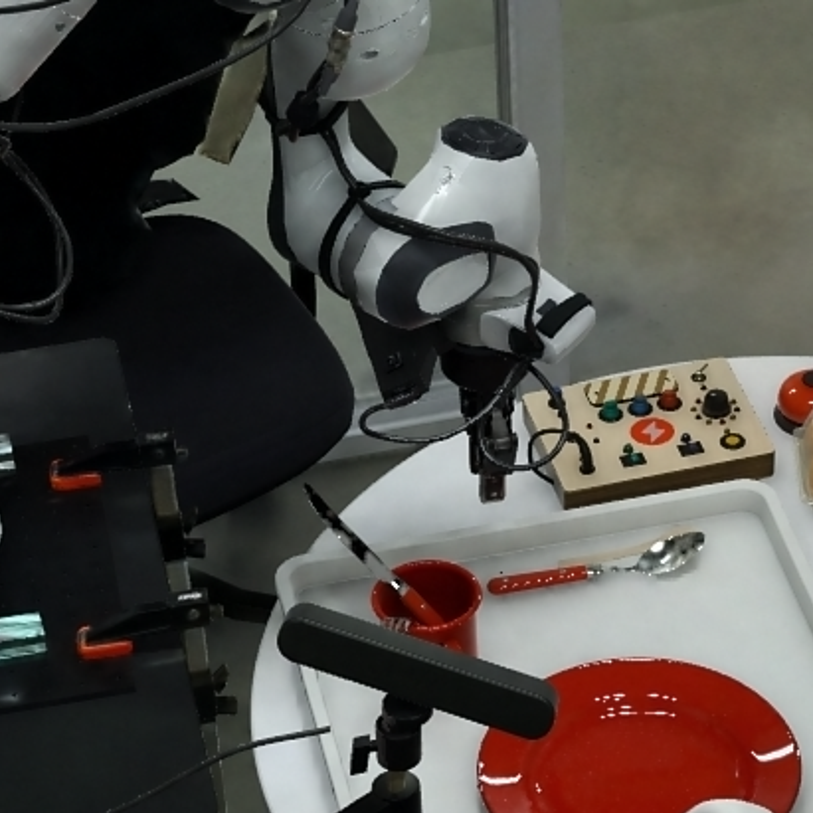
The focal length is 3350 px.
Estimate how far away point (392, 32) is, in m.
2.394
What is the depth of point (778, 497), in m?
2.927
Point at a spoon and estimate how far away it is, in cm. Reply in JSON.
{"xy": [667, 552], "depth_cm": 291.2}
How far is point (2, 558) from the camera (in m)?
2.584
